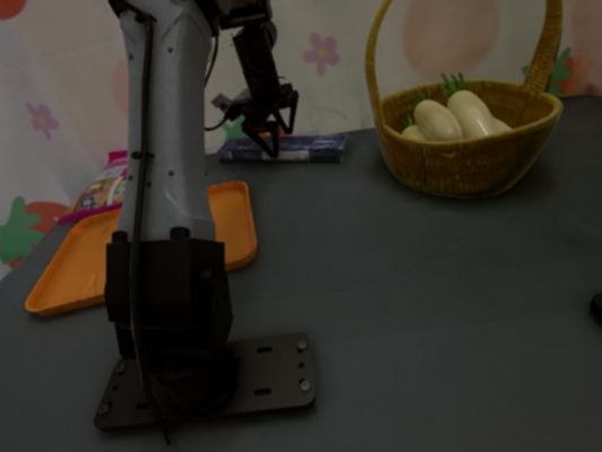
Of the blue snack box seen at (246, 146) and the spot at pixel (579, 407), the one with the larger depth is the blue snack box seen at (246, 146).
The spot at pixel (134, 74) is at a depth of 9.9 in.
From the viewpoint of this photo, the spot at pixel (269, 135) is 29.9 in away.
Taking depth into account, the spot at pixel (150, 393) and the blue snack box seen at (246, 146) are 20.3 in apart.
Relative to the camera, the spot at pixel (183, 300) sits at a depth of 8.7 in.
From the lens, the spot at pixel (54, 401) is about 12.7 in away.
